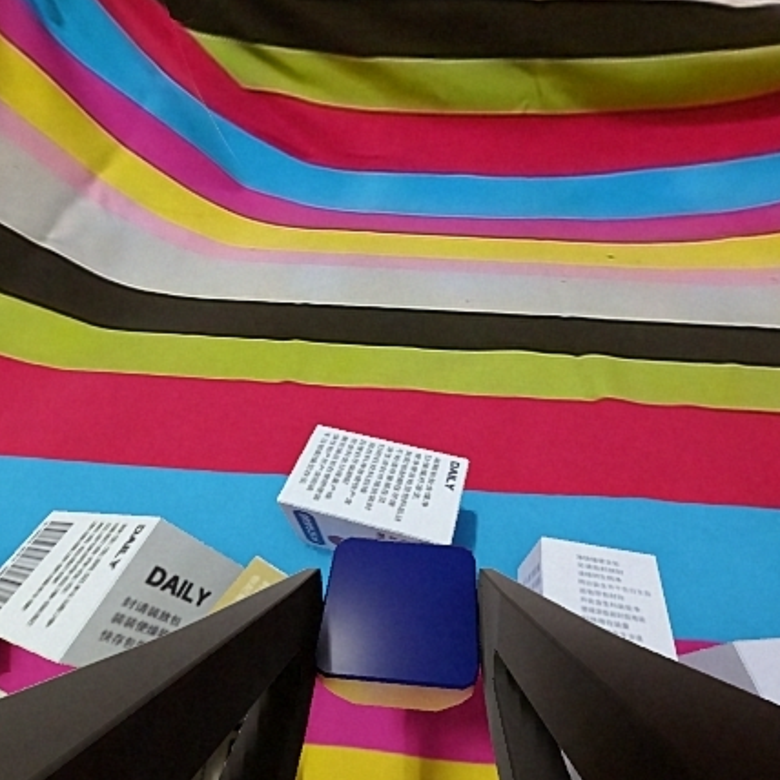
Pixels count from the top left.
Looking at the dark blue block, how wide is it?
=> about 27 millimetres
farther from camera: the white box @ column 330, row 505 or the dark blue block?
=> the white box
